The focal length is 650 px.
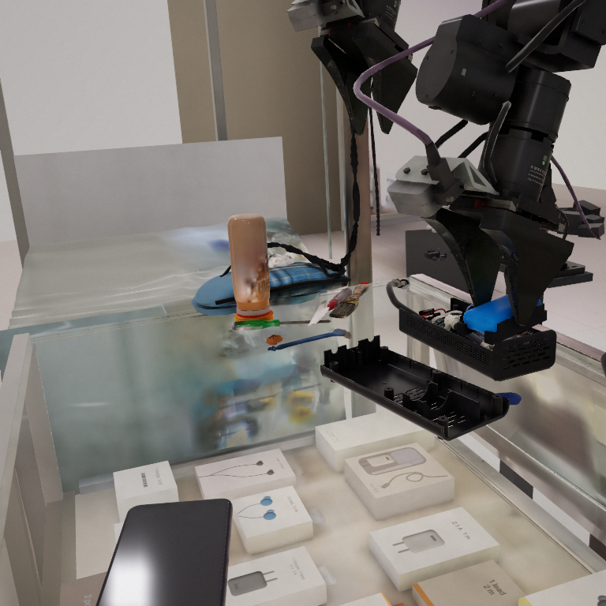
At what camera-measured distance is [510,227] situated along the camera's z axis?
1.665ft

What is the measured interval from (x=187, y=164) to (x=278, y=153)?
0.927 feet

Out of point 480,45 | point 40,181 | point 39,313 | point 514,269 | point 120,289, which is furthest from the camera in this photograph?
point 40,181

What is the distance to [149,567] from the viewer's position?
1.333ft

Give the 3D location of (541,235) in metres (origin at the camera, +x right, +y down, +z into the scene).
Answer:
(0.196, -0.055, 0.532)

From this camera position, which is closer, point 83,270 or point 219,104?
point 83,270

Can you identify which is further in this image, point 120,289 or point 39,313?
point 120,289

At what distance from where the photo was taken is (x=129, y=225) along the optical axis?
1.90 metres

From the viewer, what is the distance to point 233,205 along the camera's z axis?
1982 mm

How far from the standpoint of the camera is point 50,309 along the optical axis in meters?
1.24

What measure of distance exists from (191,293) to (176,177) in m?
0.74

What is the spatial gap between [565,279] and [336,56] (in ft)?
1.55

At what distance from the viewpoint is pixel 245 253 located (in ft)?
2.76

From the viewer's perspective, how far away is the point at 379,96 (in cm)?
75.3

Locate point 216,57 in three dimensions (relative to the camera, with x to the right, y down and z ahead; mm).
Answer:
(-248, -702, 1860)

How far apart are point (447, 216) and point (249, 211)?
1.48 meters

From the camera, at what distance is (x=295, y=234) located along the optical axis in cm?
173.6
